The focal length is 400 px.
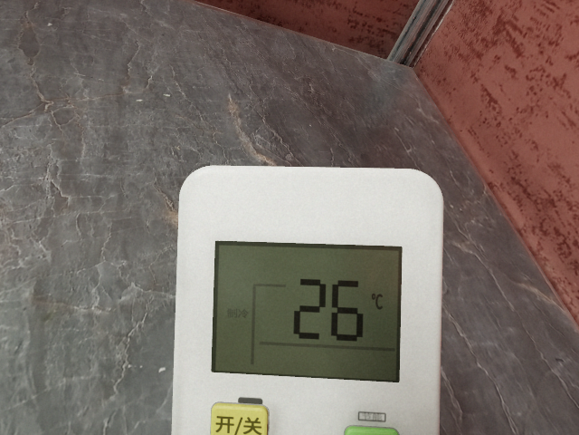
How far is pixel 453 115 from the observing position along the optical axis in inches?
23.06

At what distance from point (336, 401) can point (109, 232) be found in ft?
0.724

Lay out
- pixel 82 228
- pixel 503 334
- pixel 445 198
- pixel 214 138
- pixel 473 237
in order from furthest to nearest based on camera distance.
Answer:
pixel 445 198
pixel 473 237
pixel 214 138
pixel 503 334
pixel 82 228

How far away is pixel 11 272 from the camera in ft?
0.715

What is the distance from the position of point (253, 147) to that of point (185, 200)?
0.969ft

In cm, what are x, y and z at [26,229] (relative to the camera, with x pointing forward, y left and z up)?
(23.8, 16.1, -0.7)

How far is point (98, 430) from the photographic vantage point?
18.4cm

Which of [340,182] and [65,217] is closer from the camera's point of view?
[340,182]

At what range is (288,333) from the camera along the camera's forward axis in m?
0.079

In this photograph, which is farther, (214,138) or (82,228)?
(214,138)

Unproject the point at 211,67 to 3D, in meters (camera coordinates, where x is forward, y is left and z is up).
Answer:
(0.439, 0.087, 0.167)

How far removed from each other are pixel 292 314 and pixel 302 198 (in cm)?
2.3

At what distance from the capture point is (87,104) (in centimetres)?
33.0

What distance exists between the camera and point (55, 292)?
8.63 inches

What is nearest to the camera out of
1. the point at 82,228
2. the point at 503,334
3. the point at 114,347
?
the point at 114,347

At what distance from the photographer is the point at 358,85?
1.762ft

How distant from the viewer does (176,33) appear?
0.464m

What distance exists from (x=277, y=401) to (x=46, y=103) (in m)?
0.331

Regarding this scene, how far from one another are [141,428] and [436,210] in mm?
184

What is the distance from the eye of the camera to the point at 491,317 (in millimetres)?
326

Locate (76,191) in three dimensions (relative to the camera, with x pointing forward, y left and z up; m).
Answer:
(0.268, 0.147, 0.018)

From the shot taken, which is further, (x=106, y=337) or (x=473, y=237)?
(x=473, y=237)
